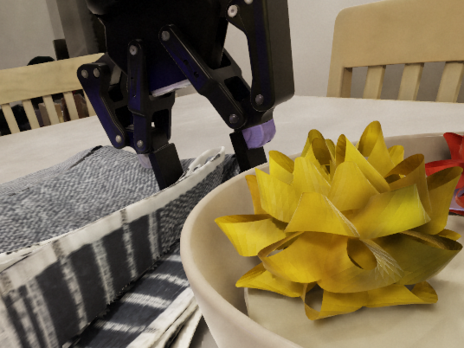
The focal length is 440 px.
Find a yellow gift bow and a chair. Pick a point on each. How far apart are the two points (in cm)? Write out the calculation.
Yellow gift bow: pixel (340, 194), depth ≈ 11.8 cm
Chair: pixel (22, 81), depth ≈ 133.6 cm
Difference across the image ≈ 66.6 cm
Depth difference = 133.6 − 11.8 = 121.8 cm
Total distance = √(difference across the image² + depth difference²) = √(66.6² + 121.8²) = 138.8 cm
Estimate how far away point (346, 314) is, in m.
0.127
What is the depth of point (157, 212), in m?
0.226
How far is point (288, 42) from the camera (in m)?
0.225
